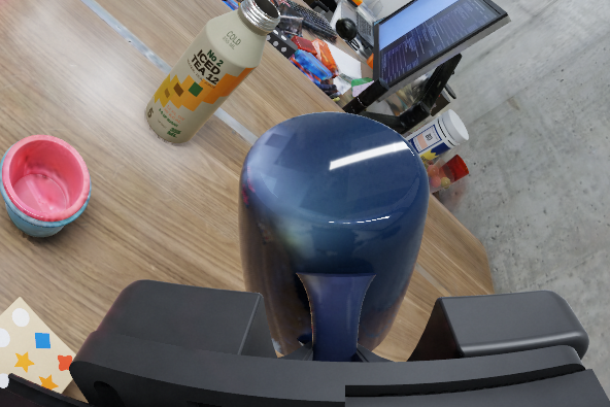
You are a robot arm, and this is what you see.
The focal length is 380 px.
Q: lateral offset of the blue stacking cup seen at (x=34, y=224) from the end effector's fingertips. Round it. 20 centimetres left to line up with the blue stacking cup seen at (x=34, y=224).
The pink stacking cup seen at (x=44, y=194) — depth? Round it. 25 centimetres, roughly.
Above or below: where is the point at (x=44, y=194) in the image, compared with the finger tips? The point at (x=44, y=194) appears above the finger tips in the image.
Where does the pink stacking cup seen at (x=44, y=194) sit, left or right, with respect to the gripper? I'd say left.
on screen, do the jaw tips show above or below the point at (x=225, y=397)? In the 2D image, the jaw tips are above the point at (x=225, y=397).
